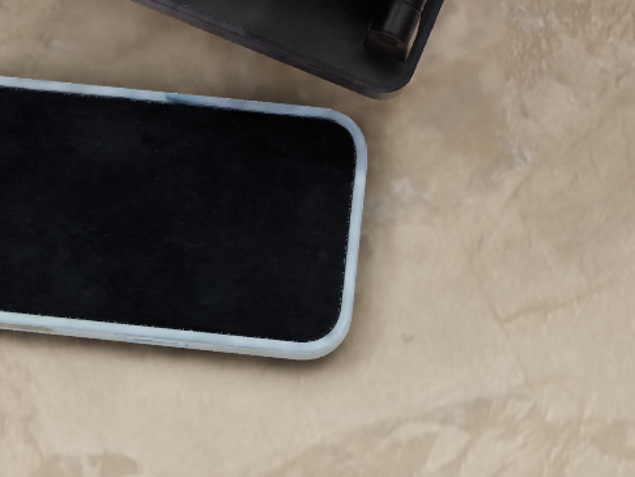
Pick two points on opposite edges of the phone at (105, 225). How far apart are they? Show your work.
True span ~ 7.7 cm
Edges: (94, 338), (119, 87)
Apparent span = sqrt((119 - 94)**2 + (338 - 87)**2) = 252 px
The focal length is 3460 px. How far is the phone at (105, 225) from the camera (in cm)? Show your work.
Distance = focal length * true span / apparent span = 3460 * 7.7 / 252 = 105.7 cm
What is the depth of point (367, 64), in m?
0.990
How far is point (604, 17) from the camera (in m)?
1.059
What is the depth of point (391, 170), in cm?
104.7
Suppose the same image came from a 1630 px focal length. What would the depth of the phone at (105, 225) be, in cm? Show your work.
Distance = focal length * true span / apparent span = 1630 * 7.7 / 252 = 49.8 cm
